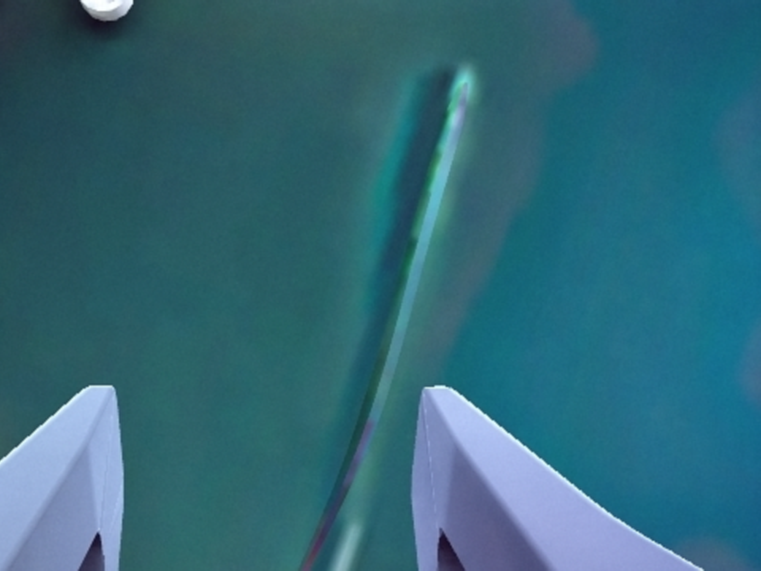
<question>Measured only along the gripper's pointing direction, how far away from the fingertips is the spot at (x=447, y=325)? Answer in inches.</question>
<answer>Around 2 inches forward.</answer>
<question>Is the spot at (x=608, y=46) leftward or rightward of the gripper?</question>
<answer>I'd say right.</answer>
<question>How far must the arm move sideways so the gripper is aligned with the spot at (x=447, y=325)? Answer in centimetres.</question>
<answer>Roughly 3 centimetres to the right.</answer>
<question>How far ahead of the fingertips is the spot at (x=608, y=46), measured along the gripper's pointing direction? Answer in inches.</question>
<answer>3 inches along the approach axis.</answer>
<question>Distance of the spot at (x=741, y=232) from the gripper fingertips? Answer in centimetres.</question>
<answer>Estimated at 10 centimetres.</answer>
